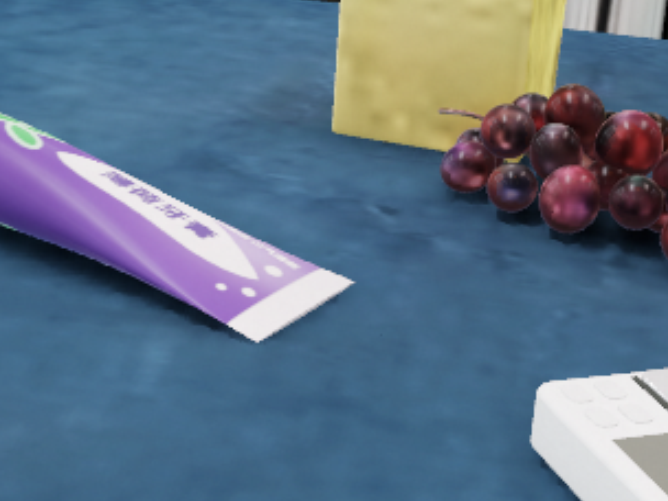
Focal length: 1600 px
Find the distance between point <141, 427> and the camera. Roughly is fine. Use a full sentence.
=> Measured from the camera, point <141, 427> is 38 centimetres away.
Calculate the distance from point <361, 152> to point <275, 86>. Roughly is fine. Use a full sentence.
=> Going straight from point <361, 152> to point <275, 86> covers 9 centimetres.
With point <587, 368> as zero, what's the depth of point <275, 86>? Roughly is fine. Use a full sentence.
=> Measured from the camera, point <275, 86> sits behind point <587, 368> by 23 centimetres.
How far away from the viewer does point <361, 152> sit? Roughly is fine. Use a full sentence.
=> The distance between the lens and point <361, 152> is 59 centimetres.
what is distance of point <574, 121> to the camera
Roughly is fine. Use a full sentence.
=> From where the picture was taken, point <574, 121> is about 54 centimetres away.
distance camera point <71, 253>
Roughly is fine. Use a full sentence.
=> Point <71, 253> has a depth from the camera of 48 centimetres.
